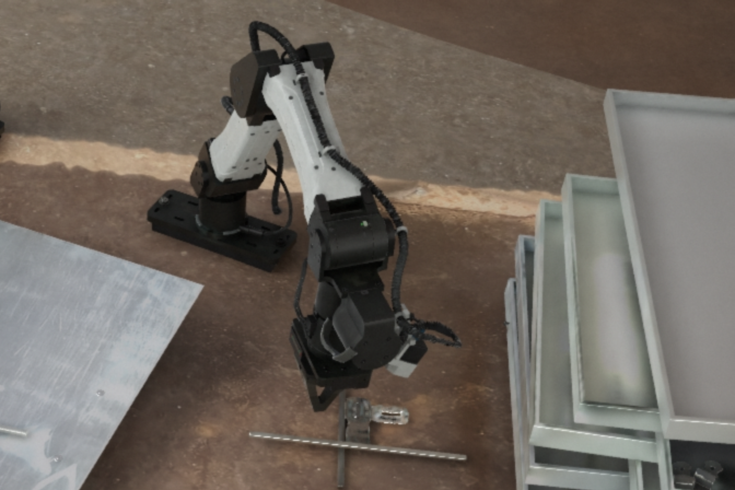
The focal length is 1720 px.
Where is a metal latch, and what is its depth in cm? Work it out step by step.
Location: (382, 419)
Endpoints: (370, 413), (408, 416)
Apparent size = √((408 − 370)² + (416 − 413)²) = 38 px
Physical size ≈ 4.6 cm
Distance = focal length × physical size ÷ apparent size = 1720 × 4.6 ÷ 38 = 208.2 cm
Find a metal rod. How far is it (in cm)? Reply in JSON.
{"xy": [354, 440], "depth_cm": 204.6}
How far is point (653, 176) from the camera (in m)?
2.152
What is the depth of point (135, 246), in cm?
231.1
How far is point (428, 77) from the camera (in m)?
2.707
